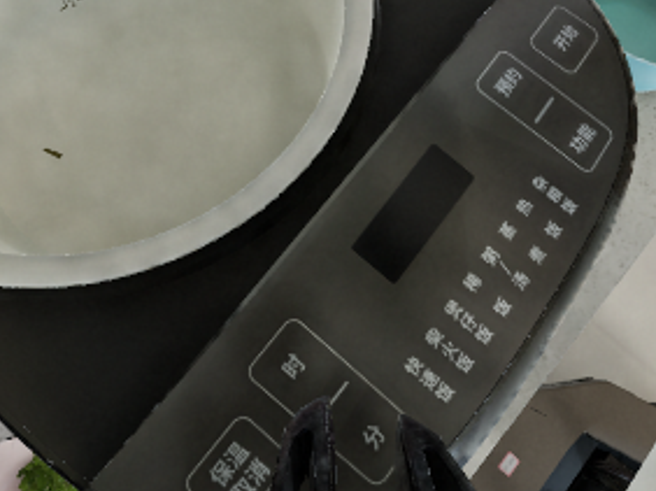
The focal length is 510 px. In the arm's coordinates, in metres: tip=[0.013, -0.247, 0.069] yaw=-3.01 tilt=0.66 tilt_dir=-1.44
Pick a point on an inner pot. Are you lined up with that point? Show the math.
Inner pot: pixel (8, 80)
Where the gripper would land, going straight down: (339, 412)
Error right in the picture ~ -0.185 m
Error up in the picture ~ 0.171 m
Picture right, in the arm's axes = (cos(yaw), sin(yaw)) = (cos(-3.01), sin(-3.01)) = (-0.991, -0.131)
Picture up, in the arm's axes = (-sin(yaw), cos(yaw)) = (0.131, -0.991)
Move = error right * picture right + error up * picture up = -0.185 * (-0.991, -0.131) + 0.171 * (0.131, -0.991) = (0.206, -0.145) m
Goal = tip + move = (0.013, -0.247) + (0.206, -0.145) = (0.219, -0.392) m
Distance to move = sqrt(0.206**2 + (-0.145)**2) = 0.252 m
Lined up (within 0.02 m)? 0.252 >= 0.02, so no
